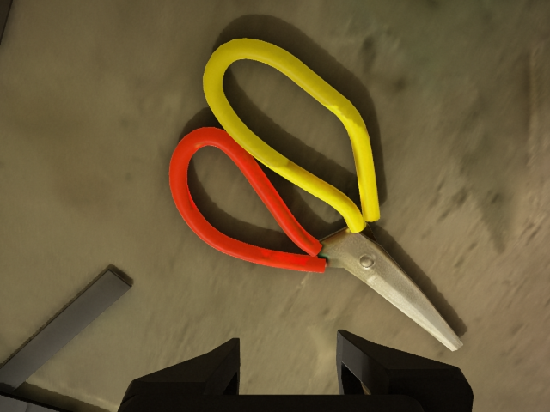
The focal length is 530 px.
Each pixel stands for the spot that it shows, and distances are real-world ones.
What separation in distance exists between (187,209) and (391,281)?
4.66 inches

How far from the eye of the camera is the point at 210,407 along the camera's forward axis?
120mm

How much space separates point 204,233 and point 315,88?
95 millimetres

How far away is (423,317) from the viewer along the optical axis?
0.998 feet

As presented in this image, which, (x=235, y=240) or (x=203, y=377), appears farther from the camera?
(x=235, y=240)

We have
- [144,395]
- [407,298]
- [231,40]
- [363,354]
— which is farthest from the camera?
[407,298]

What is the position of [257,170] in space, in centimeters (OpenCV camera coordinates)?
(-0.9, -1.8, 26.0)

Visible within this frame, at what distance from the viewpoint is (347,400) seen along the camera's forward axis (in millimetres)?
122

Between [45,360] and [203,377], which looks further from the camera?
[45,360]

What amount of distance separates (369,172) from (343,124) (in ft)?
0.090

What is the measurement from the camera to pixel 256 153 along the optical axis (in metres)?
0.255

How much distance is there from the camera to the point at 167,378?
132mm

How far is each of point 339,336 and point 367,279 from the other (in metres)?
0.103

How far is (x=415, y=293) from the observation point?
0.972ft

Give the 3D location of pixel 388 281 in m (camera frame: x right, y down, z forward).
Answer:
(0.063, 0.042, 0.293)

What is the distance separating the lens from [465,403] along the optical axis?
0.414ft

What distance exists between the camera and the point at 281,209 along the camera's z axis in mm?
269
